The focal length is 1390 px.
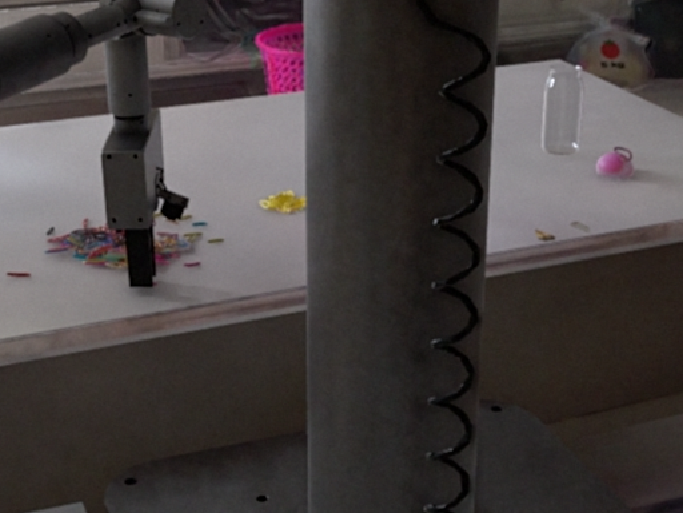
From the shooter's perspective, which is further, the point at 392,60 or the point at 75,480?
the point at 75,480

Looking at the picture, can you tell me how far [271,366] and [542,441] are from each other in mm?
321

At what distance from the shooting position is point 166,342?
1.529 meters

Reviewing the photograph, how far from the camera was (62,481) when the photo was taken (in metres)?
1.541

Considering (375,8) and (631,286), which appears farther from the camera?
(631,286)

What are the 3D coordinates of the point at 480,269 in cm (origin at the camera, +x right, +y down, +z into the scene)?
(11.9, 1.1, 118.6)

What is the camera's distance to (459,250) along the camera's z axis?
114.9cm

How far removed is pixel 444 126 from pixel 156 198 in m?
0.486

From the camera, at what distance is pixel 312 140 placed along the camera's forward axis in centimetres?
114.1

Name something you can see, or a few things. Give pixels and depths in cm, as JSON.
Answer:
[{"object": "clear container", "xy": [555, 107], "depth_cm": 190.5}]

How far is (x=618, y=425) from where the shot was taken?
6.020ft

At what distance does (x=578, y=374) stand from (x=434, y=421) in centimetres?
63.0

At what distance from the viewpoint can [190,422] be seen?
158.0 cm

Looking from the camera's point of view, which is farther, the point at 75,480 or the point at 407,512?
the point at 75,480

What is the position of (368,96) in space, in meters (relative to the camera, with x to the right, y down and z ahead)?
(0.021, -0.123, 1.084)

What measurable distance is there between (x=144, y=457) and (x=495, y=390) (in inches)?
17.89

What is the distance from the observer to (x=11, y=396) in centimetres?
147.8

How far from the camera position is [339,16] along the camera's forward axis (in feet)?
3.518
